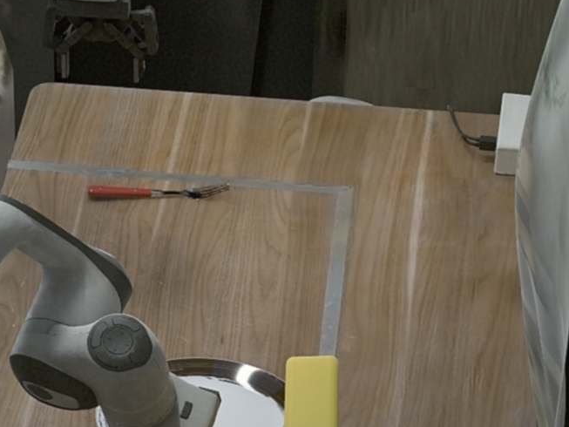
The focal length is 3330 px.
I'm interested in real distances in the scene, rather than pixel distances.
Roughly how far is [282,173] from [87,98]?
0.331 meters

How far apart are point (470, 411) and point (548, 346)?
540 millimetres

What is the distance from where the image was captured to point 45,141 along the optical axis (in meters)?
4.607

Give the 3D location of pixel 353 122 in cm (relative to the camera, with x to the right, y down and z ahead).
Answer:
(9.6, -12.7, 466.5)

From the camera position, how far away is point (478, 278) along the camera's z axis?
4.360 meters

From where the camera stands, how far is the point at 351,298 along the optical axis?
14.163ft

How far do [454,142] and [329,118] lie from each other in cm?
18.1

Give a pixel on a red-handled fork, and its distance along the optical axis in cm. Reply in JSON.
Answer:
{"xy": [125, 192], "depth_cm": 449.0}

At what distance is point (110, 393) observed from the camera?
3695 millimetres

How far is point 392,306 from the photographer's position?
4.305 meters

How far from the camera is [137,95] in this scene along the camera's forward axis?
471.1cm

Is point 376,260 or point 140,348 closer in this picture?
point 140,348

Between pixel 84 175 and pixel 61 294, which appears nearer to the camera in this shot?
pixel 61 294

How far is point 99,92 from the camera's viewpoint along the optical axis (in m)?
4.714

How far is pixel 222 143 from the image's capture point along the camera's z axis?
4.613 metres

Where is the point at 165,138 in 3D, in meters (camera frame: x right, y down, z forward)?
(-0.164, -0.104, 4.621)

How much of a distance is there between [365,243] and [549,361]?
835 mm

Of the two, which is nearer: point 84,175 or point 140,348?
point 140,348
